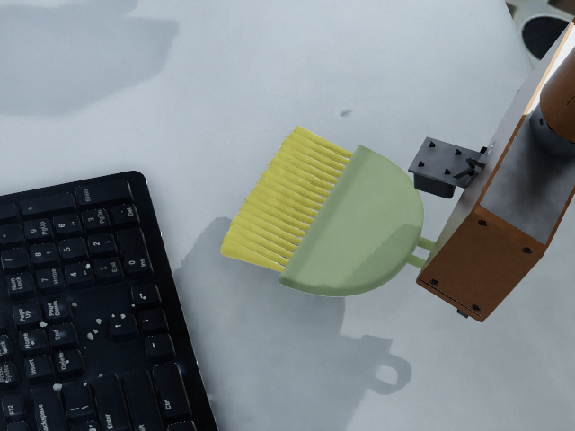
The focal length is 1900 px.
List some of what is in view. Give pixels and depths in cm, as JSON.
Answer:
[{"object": "pale green hand brush", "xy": [347, 259], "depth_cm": 114.4}]

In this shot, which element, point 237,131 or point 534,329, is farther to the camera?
point 237,131

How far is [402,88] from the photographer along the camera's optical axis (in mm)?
1304

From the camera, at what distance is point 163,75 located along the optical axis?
1.304 meters

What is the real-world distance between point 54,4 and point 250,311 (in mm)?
290

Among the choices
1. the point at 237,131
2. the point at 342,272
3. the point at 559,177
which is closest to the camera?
the point at 559,177

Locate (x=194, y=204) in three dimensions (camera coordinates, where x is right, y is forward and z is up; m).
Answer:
(-0.061, 1.242, 0.007)

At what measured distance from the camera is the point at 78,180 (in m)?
1.250

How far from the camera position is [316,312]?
3.923ft

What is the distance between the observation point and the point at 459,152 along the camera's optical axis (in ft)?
3.546

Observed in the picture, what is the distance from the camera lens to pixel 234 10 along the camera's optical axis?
1341mm

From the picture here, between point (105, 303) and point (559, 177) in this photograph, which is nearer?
point (559, 177)

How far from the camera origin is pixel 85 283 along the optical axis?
1.179 metres

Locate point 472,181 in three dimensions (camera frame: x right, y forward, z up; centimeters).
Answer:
(10.3, 106.1, 1.9)

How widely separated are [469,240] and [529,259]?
0.033 m

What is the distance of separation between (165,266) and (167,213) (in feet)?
0.171

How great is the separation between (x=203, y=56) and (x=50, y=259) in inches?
8.21

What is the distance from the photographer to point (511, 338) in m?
1.189
